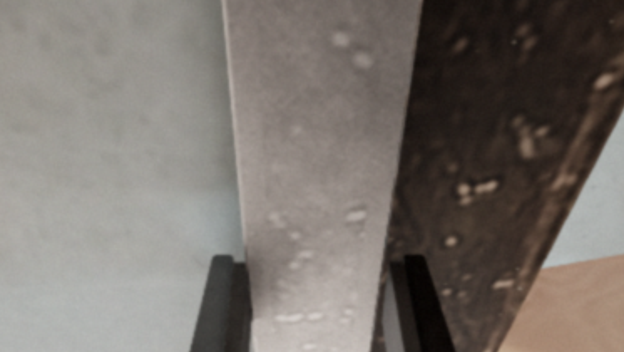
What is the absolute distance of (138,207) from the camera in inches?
5.68

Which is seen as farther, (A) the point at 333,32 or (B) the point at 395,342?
(B) the point at 395,342

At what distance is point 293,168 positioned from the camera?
115mm

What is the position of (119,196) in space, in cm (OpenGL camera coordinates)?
(-4.1, -0.5, -14.2)

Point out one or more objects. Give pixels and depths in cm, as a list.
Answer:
- grey steel flat file (305, 76): 10.3 cm

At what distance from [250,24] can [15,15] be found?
4.5 cm

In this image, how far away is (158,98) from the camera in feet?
0.412

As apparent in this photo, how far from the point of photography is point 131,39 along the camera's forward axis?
0.118 metres

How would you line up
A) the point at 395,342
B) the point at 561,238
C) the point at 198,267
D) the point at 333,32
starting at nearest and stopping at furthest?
1. the point at 333,32
2. the point at 395,342
3. the point at 198,267
4. the point at 561,238

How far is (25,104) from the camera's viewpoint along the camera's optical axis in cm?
12.7

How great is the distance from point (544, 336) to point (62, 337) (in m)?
0.946

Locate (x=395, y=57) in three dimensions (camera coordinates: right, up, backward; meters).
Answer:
(0.012, 0.017, -0.101)

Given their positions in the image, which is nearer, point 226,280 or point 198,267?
point 226,280

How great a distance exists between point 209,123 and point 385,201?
3.7 centimetres

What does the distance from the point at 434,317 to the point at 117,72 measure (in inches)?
2.85

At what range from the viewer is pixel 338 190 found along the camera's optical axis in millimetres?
119

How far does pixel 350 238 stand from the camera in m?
0.127

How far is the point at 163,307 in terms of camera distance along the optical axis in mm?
168
